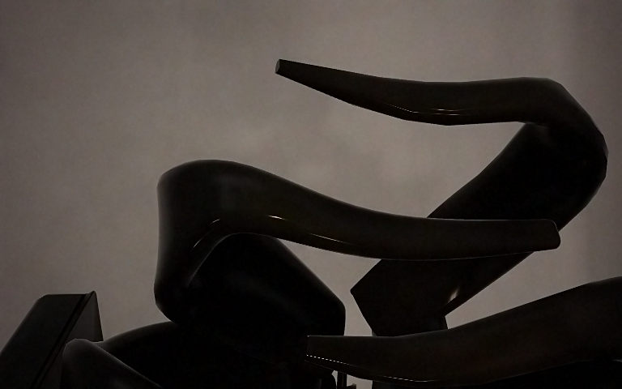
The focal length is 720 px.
the spot at 41,0 depth: 18.9 centimetres
estimated depth of the spot at 69,218: 21.1 centimetres
d_depth(the spot at 611,194, the spot at 345,44): 4.0 centimetres
the spot at 394,304 distance to camera: 10.9 centimetres
closer one (the spot at 583,65, the spot at 162,32): The spot at 162,32
the spot at 345,44 to the spot at 162,32 dist: 5.3 centimetres
